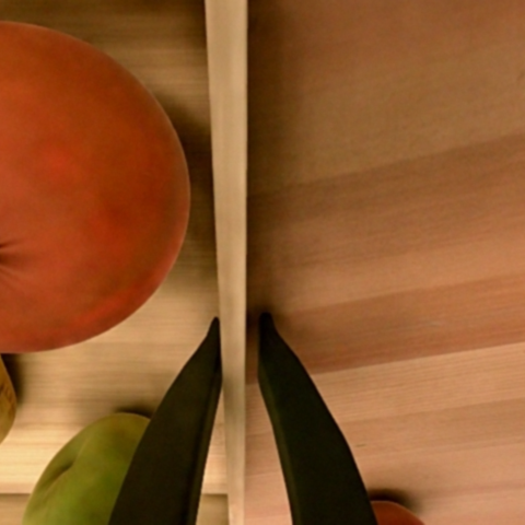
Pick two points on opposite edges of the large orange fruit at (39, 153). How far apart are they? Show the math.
Physical span ≈ 6.4 cm
Edges: (39, 26), (39, 352)
Span in pixels = 352 − 26 = 326 px
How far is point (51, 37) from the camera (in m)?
0.060
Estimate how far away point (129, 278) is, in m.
0.069
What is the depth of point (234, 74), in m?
0.070
